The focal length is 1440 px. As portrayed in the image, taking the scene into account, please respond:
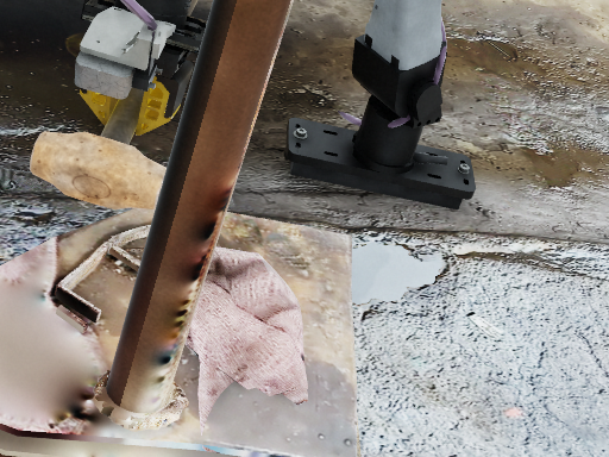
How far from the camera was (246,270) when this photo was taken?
112.4cm

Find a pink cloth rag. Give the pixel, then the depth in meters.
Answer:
(242,324), 1.097 meters

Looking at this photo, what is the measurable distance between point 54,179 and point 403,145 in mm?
458

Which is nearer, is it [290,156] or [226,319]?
[226,319]

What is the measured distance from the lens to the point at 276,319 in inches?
43.41

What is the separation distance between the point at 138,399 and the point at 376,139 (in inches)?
20.92

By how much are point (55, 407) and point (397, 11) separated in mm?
530

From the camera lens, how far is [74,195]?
1.112m

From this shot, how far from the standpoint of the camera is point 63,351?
3.446ft

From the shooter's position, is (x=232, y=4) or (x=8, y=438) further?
(x=8, y=438)

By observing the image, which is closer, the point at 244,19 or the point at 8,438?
the point at 244,19

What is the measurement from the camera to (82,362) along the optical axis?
1049 mm

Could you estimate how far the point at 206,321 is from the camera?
1087 millimetres

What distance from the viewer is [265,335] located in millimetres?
1095

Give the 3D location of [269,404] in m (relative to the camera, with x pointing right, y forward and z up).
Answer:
(-0.026, 1.073, -0.130)

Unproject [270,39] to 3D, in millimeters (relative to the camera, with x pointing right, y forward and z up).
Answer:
(-19, 826, 108)

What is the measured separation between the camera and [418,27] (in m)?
1.351

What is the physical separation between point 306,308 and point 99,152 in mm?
207
